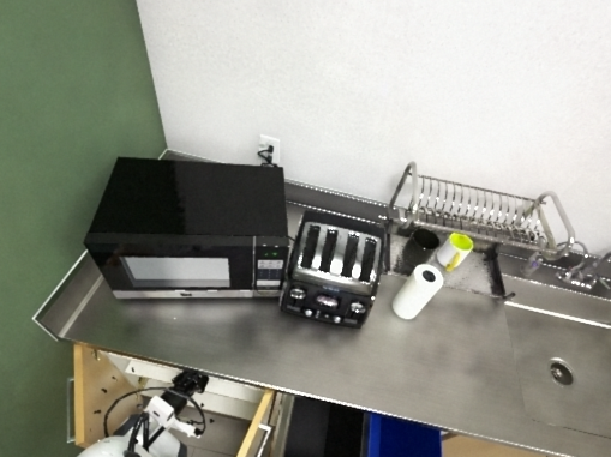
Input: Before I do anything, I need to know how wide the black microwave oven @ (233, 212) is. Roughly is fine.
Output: Approximately 48 cm.
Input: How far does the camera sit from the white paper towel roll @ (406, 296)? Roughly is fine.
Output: Approximately 104 cm.
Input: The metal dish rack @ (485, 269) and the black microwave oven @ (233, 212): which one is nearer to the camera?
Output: The black microwave oven.
